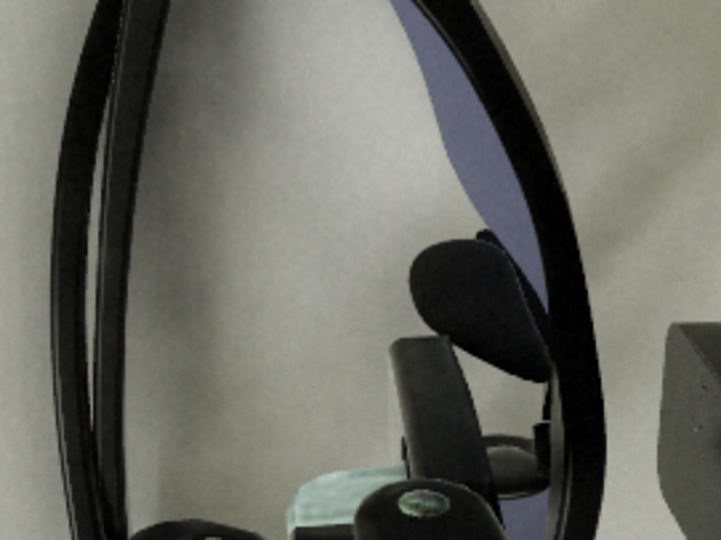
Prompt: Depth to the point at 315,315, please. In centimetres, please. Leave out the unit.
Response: 18.1

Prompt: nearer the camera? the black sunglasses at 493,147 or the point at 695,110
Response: black sunglasses at 493,147

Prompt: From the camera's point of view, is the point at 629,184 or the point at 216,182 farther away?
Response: point at 629,184

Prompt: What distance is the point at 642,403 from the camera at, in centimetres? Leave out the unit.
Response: 21.5

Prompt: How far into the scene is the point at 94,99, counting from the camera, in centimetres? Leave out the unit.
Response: 14.6

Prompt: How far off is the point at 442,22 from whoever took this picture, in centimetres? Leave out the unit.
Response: 13.6

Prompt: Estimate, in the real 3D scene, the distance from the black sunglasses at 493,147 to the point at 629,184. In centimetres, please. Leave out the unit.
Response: 3.7

